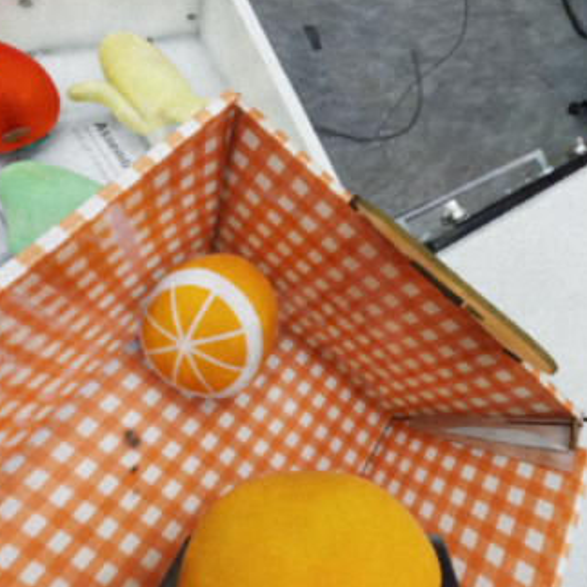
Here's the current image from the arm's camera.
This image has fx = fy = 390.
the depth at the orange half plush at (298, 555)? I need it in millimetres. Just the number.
79
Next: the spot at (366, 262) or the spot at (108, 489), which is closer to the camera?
spot at (366, 262)
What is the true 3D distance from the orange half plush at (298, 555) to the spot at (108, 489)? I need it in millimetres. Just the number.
130
